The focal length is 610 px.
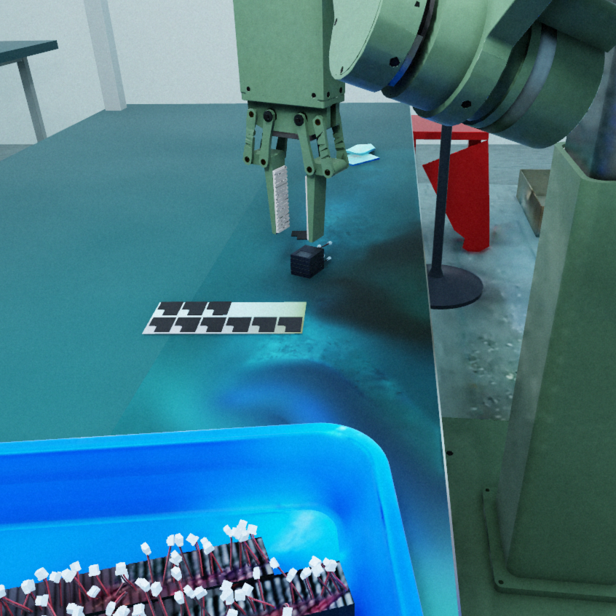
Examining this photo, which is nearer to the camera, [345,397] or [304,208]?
[345,397]

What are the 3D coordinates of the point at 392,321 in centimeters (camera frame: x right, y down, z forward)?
(8.0, 1.3, 57.6)

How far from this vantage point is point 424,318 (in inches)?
22.78

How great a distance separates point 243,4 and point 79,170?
2.038 ft

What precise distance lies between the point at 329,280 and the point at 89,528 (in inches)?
14.43

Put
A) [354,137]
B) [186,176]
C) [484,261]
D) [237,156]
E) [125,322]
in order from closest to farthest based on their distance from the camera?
[125,322]
[186,176]
[237,156]
[354,137]
[484,261]

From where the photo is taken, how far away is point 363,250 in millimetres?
724

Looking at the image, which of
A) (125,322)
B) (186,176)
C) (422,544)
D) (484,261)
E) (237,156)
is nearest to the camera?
(422,544)

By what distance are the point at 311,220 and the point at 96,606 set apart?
0.418 m

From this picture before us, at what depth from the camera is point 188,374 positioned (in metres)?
0.512

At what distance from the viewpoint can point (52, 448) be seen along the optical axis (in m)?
0.370

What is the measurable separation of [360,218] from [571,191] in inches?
11.98

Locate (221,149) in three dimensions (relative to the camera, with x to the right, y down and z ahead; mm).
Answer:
(-161, -296, 1161)

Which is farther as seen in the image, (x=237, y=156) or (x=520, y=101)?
(x=237, y=156)

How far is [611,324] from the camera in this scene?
593mm

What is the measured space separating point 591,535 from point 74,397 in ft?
2.040

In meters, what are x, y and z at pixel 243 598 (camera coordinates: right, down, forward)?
(-0.029, 0.128, 0.267)

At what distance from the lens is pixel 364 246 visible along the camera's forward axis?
73.6cm

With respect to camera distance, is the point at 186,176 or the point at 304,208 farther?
the point at 186,176

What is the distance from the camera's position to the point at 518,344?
6.232 ft

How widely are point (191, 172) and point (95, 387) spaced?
61.1cm

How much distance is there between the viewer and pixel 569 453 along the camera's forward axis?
26.63 inches

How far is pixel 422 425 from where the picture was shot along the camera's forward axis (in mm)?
442
